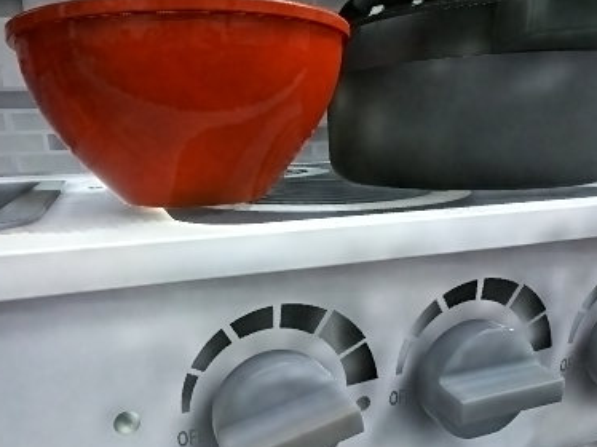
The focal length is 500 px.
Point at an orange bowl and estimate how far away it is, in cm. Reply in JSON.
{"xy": [256, 71], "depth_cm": 13.0}
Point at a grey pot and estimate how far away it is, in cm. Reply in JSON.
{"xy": [564, 125], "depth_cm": 16.1}
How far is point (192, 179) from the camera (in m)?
0.149
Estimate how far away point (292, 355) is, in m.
0.144
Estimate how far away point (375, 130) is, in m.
0.183
